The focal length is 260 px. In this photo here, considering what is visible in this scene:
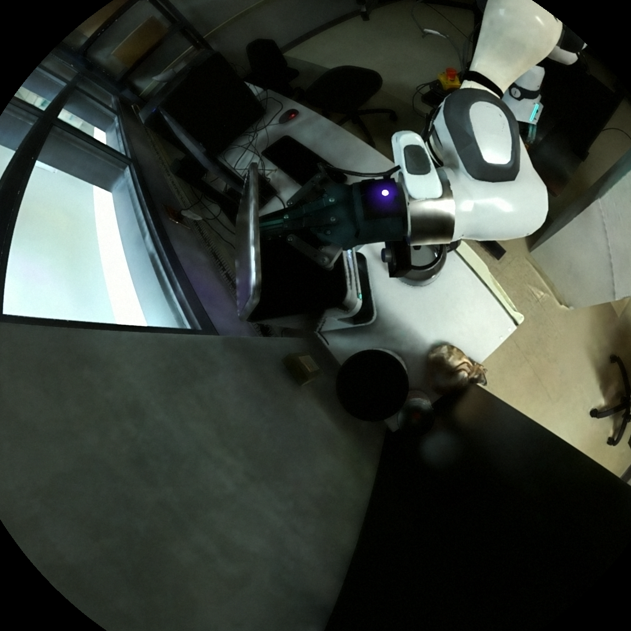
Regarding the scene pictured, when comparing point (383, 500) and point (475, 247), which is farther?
point (475, 247)

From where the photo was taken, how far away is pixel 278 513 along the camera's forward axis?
0.261 metres

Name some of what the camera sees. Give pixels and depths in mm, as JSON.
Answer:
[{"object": "crumpled brown bag", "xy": [456, 365], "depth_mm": 588}, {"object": "black chair", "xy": [342, 88], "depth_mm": 1246}, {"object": "computer monitor", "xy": [198, 164], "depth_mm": 753}]

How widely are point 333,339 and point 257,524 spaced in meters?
0.575

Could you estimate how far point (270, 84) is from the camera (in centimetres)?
124.9

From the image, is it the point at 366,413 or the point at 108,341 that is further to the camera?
the point at 366,413

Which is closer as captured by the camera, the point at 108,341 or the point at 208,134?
the point at 108,341

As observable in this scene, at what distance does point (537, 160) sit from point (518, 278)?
3.091 feet

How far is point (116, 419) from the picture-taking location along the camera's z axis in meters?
0.190

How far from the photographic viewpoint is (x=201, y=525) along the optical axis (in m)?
0.178

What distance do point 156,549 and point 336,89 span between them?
2030mm

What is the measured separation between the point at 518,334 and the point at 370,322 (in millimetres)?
1201

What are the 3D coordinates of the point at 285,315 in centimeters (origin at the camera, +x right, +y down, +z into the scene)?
(-4.9, 0.0, 42.7)

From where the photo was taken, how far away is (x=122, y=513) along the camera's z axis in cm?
12.9

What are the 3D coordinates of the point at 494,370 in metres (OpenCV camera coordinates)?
(1.056, 0.323, 1.279)

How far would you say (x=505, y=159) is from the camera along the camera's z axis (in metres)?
0.173

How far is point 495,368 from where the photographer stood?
4.192 ft

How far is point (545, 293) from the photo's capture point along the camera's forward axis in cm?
119.0
